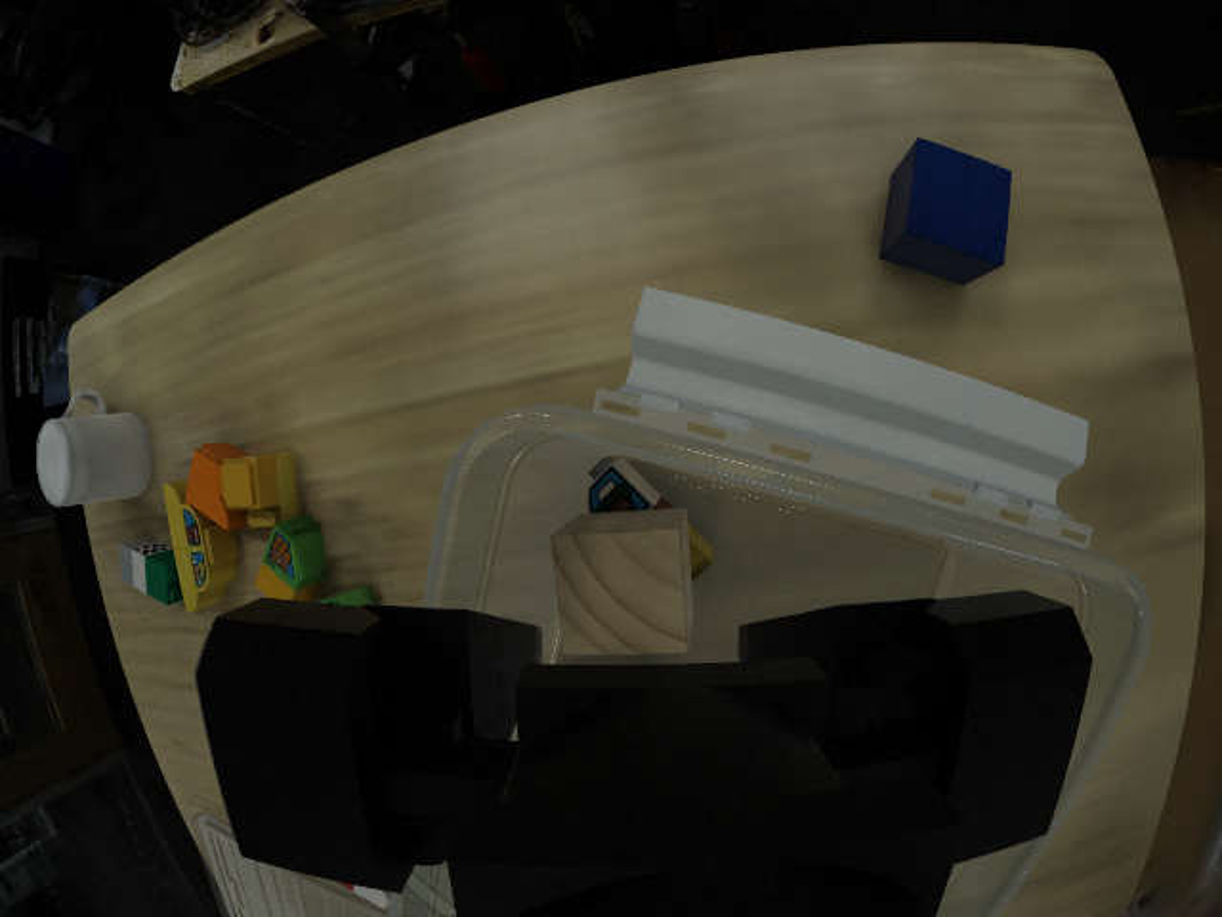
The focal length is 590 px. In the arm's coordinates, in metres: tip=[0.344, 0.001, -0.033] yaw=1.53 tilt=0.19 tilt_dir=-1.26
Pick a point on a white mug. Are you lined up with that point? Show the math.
White mug: at (119, 457)
Where the gripper would land: (653, 602)
Error right in the image ~ -0.410 m
Error up in the image ~ 0.047 m
Image right, in the arm's axes = (cos(yaw), sin(yaw)) = (cos(1.53), sin(1.53)) = (0.041, 0.999)
Image up, in the arm's axes = (-sin(yaw), cos(yaw)) = (-0.999, 0.041)
Move = error right * image right + error up * image up = -0.410 * (0.041, 0.999) + 0.047 * (-0.999, 0.041) = (-0.064, -0.408) m
Goal = tip + move = (0.344, 0.001) + (-0.064, -0.408) = (0.280, -0.407) m
Distance to move = sqrt((-0.064)**2 + (-0.408)**2) = 0.413 m
Lined up (within 0.02 m)? 0.413 >= 0.02, so no
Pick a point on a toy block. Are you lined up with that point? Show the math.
Toy block: at (631, 495)
Where the gripper would land: (653, 602)
Error right in the image ~ -0.016 m
Error up in the image ~ 0.035 m
Image right, in the arm's axes = (cos(yaw), sin(yaw)) = (cos(1.53), sin(1.53)) = (0.041, 0.999)
Image up, in the arm's axes = (-sin(yaw), cos(yaw)) = (-0.999, 0.041)
Move = error right * image right + error up * image up = -0.016 * (0.041, 0.999) + 0.035 * (-0.999, 0.041) = (-0.036, -0.015) m
Goal = tip + move = (0.344, 0.001) + (-0.036, -0.015) = (0.308, -0.014) m
Distance to move = sqrt((-0.036)**2 + (-0.015)**2) = 0.039 m
Lined up (within 0.02 m)? 0.039 >= 0.02, so no
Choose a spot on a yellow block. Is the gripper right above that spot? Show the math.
Yellow block: at (252, 488)
Where the gripper would land: (653, 602)
Error right in the image ~ -0.243 m
Error up in the image ~ 0.031 m
Image right, in the arm's axes = (cos(yaw), sin(yaw)) = (cos(1.53), sin(1.53)) = (0.041, 0.999)
Image up, in the arm's axes = (-sin(yaw), cos(yaw)) = (-0.999, 0.041)
Move = error right * image right + error up * image up = -0.243 * (0.041, 0.999) + 0.031 * (-0.999, 0.041) = (-0.041, -0.241) m
Goal = tip + move = (0.344, 0.001) + (-0.041, -0.241) = (0.303, -0.240) m
Distance to move = sqrt((-0.041)**2 + (-0.241)**2) = 0.244 m
Lined up (within 0.02 m)? 0.244 >= 0.02, so no
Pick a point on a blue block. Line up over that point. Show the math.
Blue block: at (948, 190)
Where the gripper would land: (653, 602)
Error right in the image ~ 0.135 m
Error up in the image ~ 0.181 m
Image right, in the arm's axes = (cos(yaw), sin(yaw)) = (cos(1.53), sin(1.53)) = (0.041, 0.999)
Image up, in the arm's axes = (-sin(yaw), cos(yaw)) = (-0.999, 0.041)
Move = error right * image right + error up * image up = 0.135 * (0.041, 0.999) + 0.181 * (-0.999, 0.041) = (-0.175, 0.142) m
Goal = tip + move = (0.344, 0.001) + (-0.175, 0.142) = (0.169, 0.143) m
Distance to move = sqrt((-0.175)**2 + 0.142**2) = 0.225 m
Already lined up (within 0.02 m)? 0.225 >= 0.02, so no
